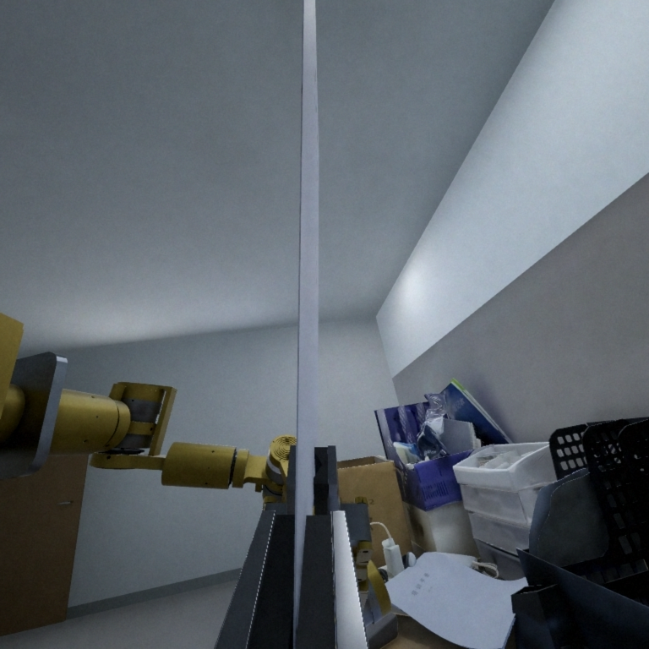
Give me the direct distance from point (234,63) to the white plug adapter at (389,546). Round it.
Approximately 1.94 meters.
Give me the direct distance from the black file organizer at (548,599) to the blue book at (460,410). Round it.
Approximately 0.59 meters.
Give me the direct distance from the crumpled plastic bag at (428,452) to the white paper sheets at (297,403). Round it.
Approximately 1.01 meters.
